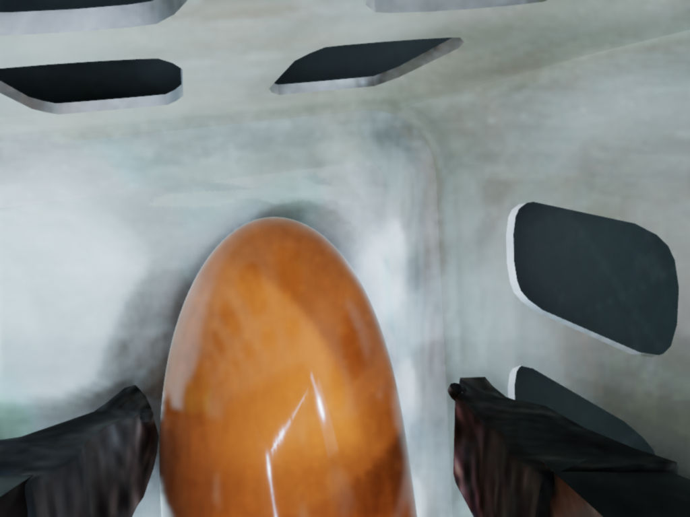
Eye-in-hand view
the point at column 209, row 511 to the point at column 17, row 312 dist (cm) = 4.3
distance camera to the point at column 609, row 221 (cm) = 12.1
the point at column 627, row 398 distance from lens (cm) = 7.4
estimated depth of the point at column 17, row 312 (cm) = 9.0
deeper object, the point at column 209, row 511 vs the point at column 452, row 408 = point at column 452, row 408
